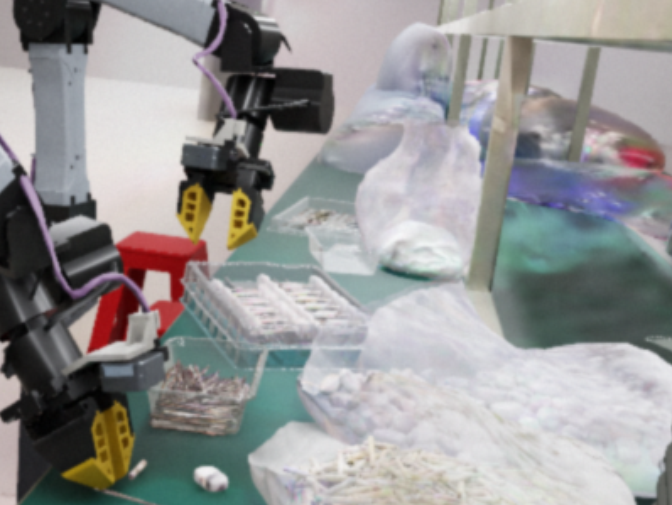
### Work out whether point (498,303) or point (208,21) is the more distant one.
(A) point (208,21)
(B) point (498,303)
(B) point (498,303)

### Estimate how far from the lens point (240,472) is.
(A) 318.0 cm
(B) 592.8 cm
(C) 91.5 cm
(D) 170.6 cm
(C) 91.5 cm

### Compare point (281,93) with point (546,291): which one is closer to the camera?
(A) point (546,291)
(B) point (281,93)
(B) point (281,93)

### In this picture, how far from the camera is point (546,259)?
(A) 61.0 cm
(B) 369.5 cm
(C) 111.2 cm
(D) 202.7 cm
(D) 202.7 cm

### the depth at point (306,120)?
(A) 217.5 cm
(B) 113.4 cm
(B) 113.4 cm

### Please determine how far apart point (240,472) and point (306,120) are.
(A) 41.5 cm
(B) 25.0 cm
(A) 41.5 cm

